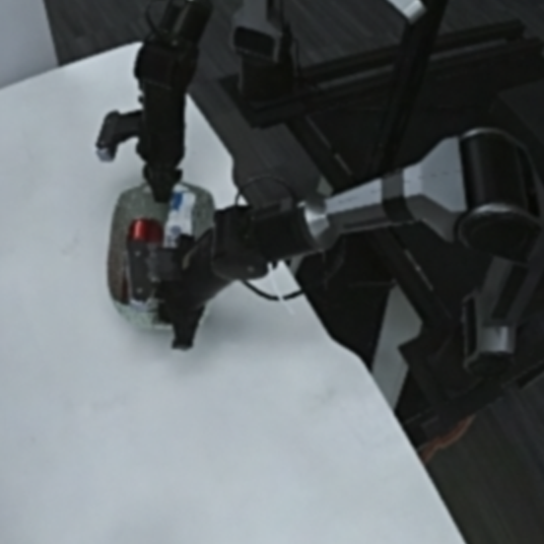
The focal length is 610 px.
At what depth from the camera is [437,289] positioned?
0.962 meters

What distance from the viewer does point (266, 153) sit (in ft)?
6.754

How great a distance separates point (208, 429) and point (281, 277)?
0.266m

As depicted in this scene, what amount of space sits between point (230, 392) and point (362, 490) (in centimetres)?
22.9

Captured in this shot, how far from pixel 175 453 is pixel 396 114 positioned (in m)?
0.545

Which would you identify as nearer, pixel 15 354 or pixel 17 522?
pixel 17 522

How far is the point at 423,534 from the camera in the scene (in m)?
0.754

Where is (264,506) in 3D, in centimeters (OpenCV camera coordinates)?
(-0.4, 30.7, 75.6)

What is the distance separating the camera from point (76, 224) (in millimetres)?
955

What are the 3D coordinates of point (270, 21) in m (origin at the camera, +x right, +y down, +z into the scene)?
(0.007, -0.406, 0.928)

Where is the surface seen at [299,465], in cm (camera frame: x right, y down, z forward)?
(4.1, 26.0, 78.9)

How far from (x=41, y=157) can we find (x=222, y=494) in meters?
0.668

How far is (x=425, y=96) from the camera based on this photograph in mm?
1202

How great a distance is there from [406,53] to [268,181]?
128.3cm

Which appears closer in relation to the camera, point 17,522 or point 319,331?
point 17,522

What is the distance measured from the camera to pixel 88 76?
1143 mm

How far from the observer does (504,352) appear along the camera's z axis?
26.31 inches

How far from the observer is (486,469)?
5.113 feet

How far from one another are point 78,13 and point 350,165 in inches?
75.68

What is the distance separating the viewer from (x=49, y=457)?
756 mm
